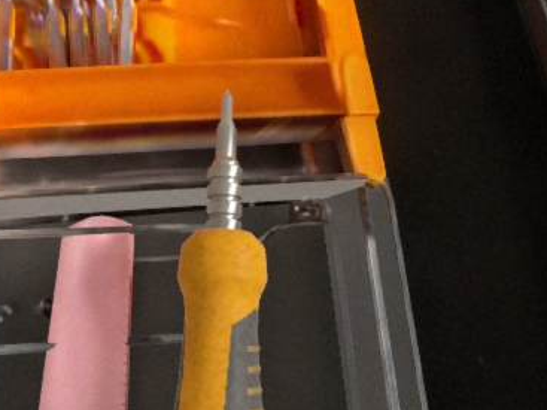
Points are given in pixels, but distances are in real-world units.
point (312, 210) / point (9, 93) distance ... 2.6 inches
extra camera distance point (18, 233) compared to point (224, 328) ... 0.8 inches
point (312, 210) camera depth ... 5.0 inches
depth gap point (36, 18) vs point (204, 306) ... 1.6 inches
